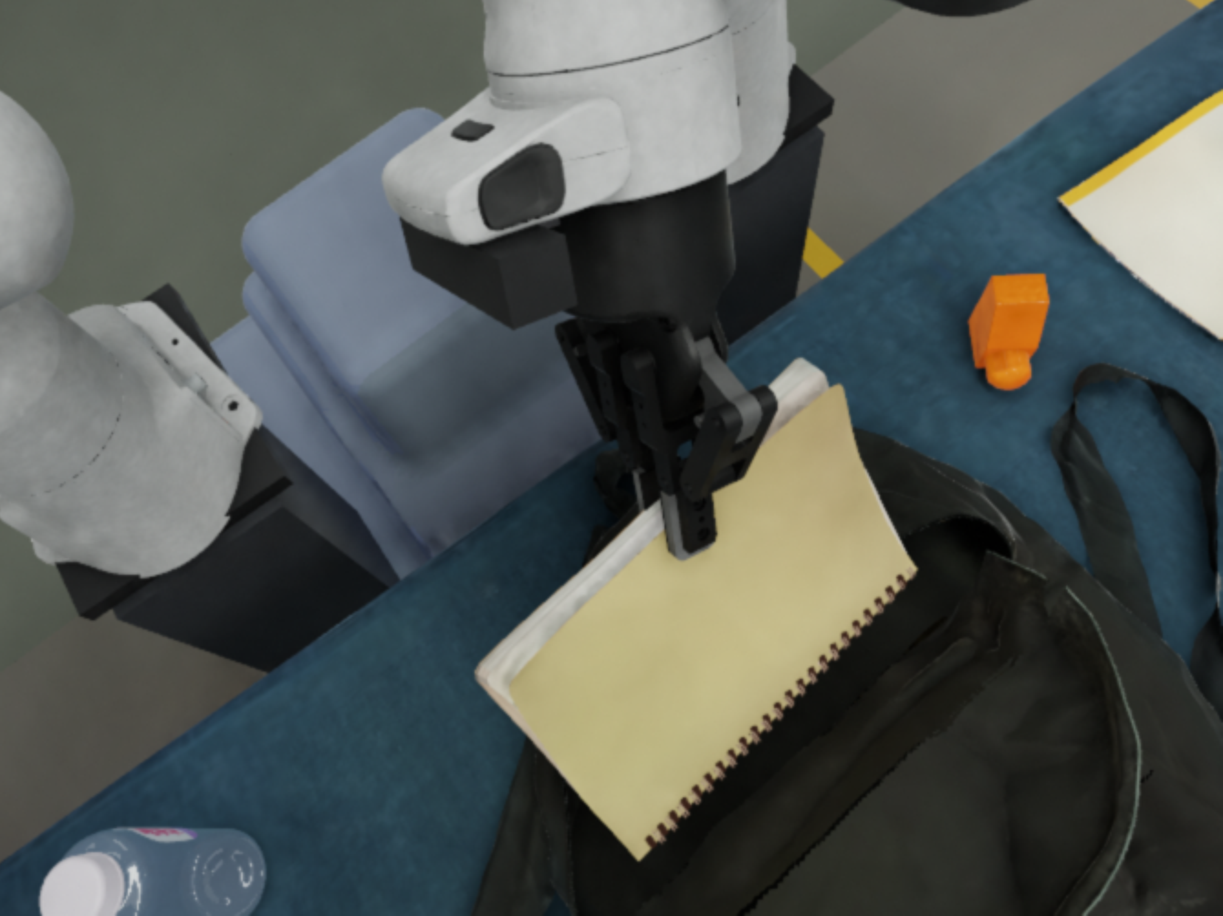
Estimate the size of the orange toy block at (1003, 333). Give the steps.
Real span ≈ 7.3 cm
Endpoints: (991, 383), (1018, 275)
Span in the image = √((1018 − 991)² + (383 − 275)²) = 111 px
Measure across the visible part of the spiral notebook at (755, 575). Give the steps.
Real span ≈ 21.0 cm
Endpoints: (555, 768), (865, 470)
Span in the image = √((865 − 555)² + (768 − 470)²) = 430 px
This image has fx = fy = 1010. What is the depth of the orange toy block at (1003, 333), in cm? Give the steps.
Distance = focal length × real span / span in the image = 1010 × 7.3 / 111 = 66.4 cm
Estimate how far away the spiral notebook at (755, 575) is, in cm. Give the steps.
Distance = focal length × real span / span in the image = 1010 × 21.0 / 430 = 49.3 cm
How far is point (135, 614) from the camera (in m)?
0.728
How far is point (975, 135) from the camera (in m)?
1.650
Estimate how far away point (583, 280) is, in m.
0.373
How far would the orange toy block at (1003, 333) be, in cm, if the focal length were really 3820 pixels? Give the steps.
Distance = focal length × real span / span in the image = 3820 × 7.3 / 111 = 251.2 cm
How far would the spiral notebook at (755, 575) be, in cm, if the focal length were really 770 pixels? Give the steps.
Distance = focal length × real span / span in the image = 770 × 21.0 / 430 = 37.6 cm
